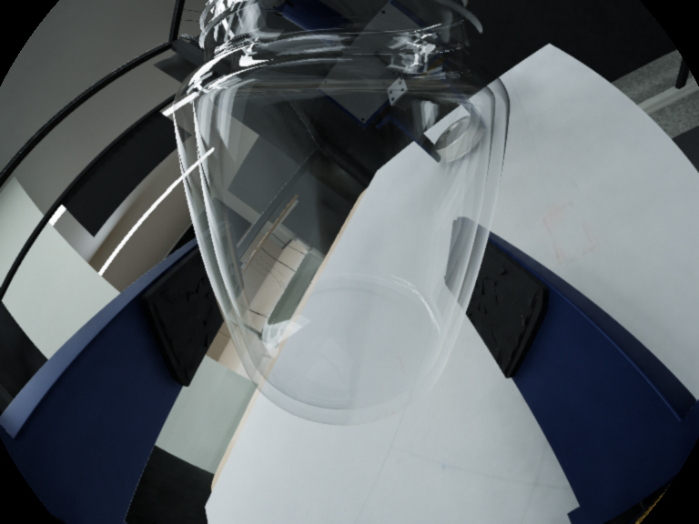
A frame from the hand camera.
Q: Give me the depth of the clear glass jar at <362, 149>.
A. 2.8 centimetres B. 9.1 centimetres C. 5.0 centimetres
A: A.
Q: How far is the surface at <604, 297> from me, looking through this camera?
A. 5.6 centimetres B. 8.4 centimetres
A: B.
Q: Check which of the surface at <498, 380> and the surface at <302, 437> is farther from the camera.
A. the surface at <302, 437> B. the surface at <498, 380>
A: A.
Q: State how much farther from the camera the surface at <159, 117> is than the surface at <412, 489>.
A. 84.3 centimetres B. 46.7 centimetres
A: A.
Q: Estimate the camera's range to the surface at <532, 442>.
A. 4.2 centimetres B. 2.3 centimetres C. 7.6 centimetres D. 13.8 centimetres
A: C.
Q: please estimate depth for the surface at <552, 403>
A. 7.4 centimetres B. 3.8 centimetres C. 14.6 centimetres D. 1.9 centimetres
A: B.
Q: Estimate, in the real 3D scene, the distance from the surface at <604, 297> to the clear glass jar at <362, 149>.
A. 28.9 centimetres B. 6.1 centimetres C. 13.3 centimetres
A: C.
